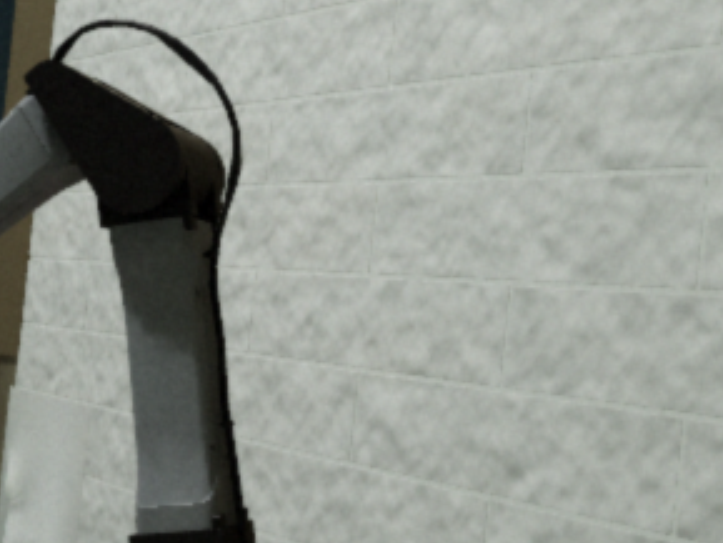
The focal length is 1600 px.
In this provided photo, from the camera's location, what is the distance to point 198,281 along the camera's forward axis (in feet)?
3.28

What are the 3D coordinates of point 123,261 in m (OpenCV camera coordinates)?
(-0.149, -0.006, 0.995)

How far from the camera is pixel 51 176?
102.1 cm

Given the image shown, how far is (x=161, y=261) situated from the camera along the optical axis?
989 millimetres

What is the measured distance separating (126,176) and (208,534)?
226 mm

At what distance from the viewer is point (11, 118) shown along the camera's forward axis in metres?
1.02

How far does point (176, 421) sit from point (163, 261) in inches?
3.94

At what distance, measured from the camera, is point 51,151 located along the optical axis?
101.1 centimetres

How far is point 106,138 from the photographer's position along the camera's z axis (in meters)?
0.99

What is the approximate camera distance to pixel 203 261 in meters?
1.01

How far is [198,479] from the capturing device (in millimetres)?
977

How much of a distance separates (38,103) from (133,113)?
74mm

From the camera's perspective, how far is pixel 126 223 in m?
0.99

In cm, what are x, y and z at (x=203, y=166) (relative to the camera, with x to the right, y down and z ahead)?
(-10.1, -6.7, 102.0)

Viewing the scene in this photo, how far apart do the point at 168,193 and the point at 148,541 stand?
215 millimetres

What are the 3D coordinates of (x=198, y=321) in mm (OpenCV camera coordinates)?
(-101, 31, 992)
